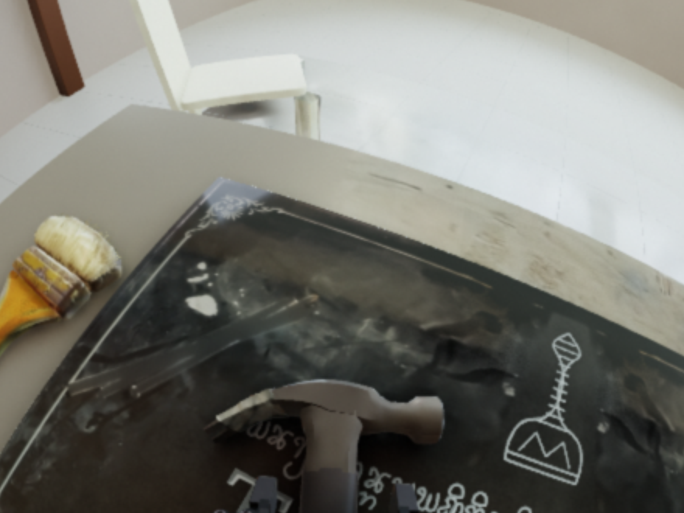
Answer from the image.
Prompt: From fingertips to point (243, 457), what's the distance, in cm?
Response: About 6.5 centimetres

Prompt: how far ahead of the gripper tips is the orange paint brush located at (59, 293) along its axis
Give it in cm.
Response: About 12.4 centimetres

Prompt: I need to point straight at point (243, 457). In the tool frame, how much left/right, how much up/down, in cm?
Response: Left by 5.0 centimetres, down by 1.1 centimetres

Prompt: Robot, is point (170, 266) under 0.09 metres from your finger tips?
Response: No

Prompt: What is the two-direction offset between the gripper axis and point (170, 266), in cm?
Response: Left by 12.6 centimetres, up by 7.7 centimetres

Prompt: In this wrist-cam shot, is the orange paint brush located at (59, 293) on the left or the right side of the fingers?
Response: Left

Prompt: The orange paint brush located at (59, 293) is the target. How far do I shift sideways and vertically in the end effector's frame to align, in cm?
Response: Left by 22.3 centimetres, up by 6.0 centimetres

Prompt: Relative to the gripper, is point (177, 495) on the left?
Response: Yes

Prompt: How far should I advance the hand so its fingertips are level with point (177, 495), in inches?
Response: About 0.8 inches

